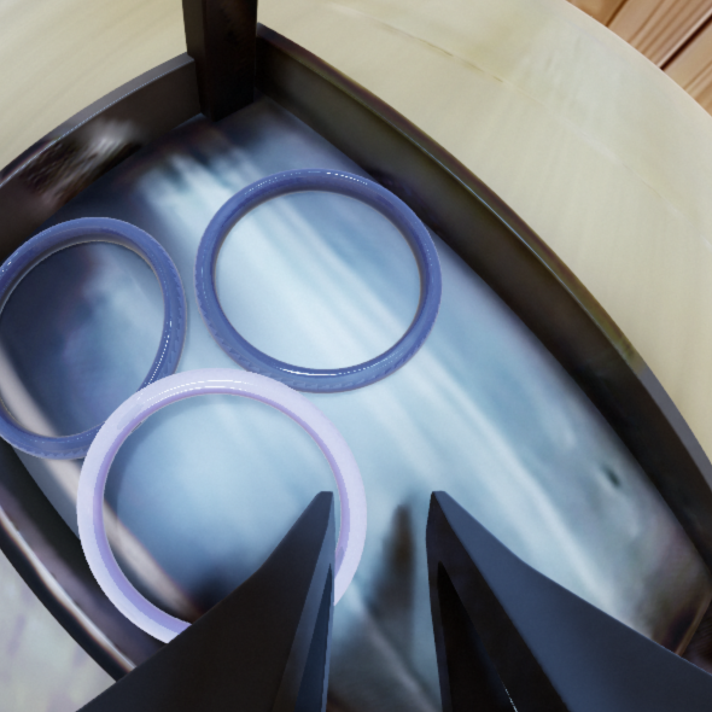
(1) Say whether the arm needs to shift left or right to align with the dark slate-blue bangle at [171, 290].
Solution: Easy: left.
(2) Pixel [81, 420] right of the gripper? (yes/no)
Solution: No.
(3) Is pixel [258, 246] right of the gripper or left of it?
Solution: Left!
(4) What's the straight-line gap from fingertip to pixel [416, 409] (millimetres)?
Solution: Pixel [416, 409] is 35 millimetres away.
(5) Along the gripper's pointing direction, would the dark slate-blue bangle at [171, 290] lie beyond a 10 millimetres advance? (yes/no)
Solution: Yes.
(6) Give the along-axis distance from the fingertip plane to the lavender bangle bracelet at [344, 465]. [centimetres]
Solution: About 1.0 centimetres.
